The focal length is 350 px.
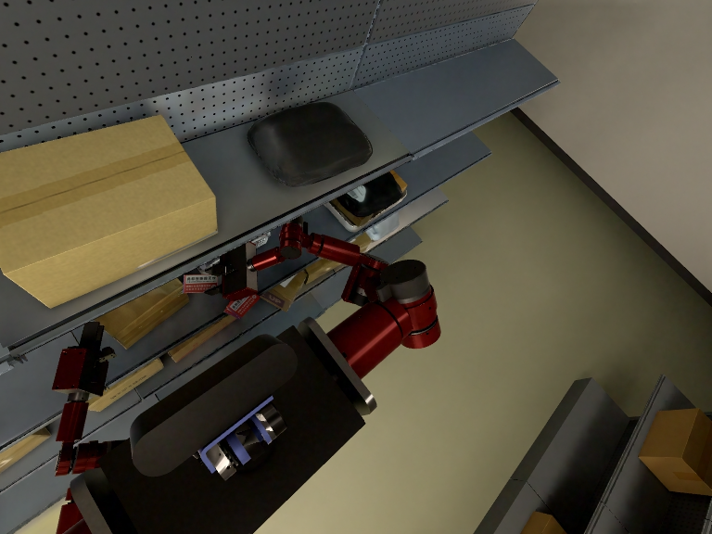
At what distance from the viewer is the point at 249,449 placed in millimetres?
338

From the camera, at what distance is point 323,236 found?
0.95 metres

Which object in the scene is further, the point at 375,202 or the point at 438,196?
the point at 438,196

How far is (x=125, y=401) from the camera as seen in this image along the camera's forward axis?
1300 mm

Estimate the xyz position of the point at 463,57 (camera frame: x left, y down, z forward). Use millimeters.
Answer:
(-413, -810, 1342)

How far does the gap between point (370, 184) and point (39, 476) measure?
6.077 ft

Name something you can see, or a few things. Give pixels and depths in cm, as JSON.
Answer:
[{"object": "carton", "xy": [89, 197], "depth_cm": 55.8}, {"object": "black bag", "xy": [337, 147], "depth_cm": 84.9}]

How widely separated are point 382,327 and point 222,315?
0.66 meters

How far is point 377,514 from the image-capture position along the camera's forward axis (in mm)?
1908

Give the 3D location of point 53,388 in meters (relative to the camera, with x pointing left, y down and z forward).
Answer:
(0.609, 0.245, 0.700)

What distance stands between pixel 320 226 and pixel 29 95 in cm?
90.2

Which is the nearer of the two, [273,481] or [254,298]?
[273,481]

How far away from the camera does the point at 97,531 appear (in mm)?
395

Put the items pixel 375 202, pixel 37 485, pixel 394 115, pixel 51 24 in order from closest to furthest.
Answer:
pixel 51 24, pixel 394 115, pixel 375 202, pixel 37 485

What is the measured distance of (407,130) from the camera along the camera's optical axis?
41.77 inches

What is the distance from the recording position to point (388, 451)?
206.6cm

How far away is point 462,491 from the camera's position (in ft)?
6.83

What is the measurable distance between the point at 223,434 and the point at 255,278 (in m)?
0.65
